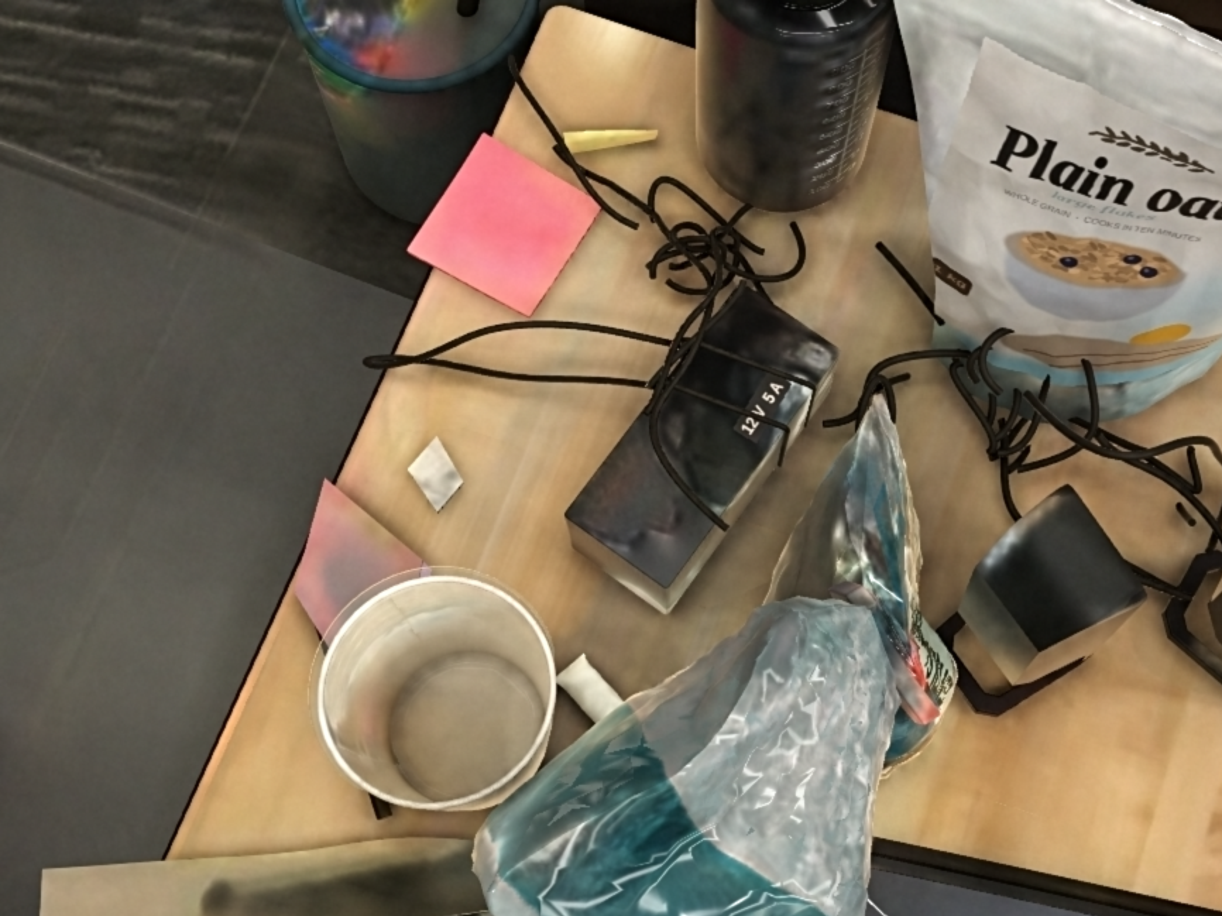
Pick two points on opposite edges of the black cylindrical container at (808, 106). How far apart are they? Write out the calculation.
Real size ≈ 8.9 cm
Endpoints: (696, 106), (876, 106)
Size in pixels = 876 - 696 = 180 px
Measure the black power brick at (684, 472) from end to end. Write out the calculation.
Real size ≈ 15.3 cm
Endpoints: (608, 573), (801, 322)
Size in pixels = √((801 - 608)² + (573 - 322)²) = 317 px
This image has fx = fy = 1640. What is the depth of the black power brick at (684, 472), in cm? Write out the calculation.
Depth = focal length × real size / size in pixels = 1640 × 15.3 / 317 = 79.2 cm
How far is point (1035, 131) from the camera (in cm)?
65.3
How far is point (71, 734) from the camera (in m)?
1.761
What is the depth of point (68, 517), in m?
1.825
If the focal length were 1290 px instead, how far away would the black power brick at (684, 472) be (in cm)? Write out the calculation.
Depth = focal length × real size / size in pixels = 1290 × 15.3 / 317 = 62.3 cm
